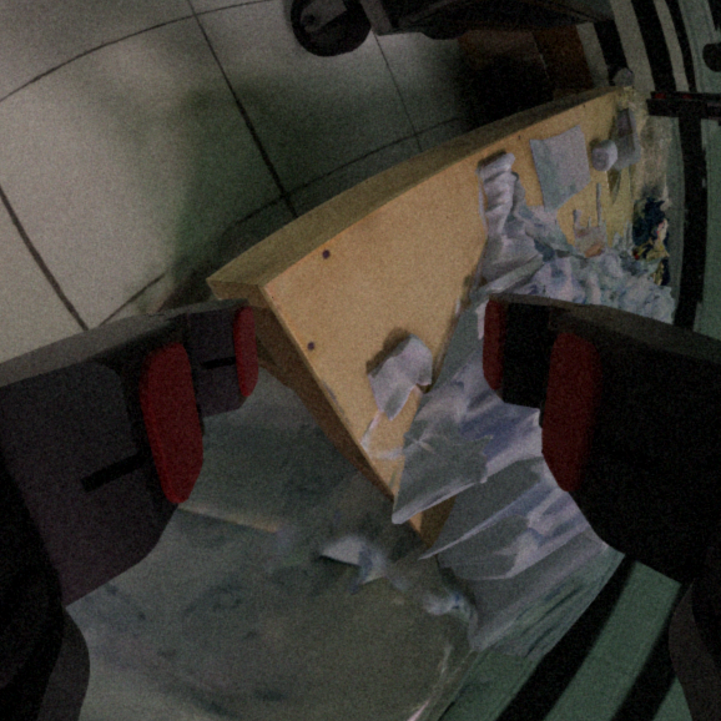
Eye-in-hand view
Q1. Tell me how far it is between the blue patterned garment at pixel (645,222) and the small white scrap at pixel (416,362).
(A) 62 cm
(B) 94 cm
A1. (B) 94 cm

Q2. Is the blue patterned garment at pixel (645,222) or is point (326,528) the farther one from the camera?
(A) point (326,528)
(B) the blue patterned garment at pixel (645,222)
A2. (B) the blue patterned garment at pixel (645,222)

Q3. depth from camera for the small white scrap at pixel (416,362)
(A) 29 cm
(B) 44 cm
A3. (A) 29 cm

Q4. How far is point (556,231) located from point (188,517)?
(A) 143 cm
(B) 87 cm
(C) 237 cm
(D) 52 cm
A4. (D) 52 cm

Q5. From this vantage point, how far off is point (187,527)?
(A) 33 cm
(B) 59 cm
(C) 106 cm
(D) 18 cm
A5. (A) 33 cm

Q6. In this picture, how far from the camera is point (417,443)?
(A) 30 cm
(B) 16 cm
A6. (A) 30 cm

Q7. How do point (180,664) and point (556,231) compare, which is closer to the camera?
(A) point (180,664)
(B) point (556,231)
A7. (A) point (180,664)

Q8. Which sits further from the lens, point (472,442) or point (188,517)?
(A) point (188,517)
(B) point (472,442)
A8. (A) point (188,517)

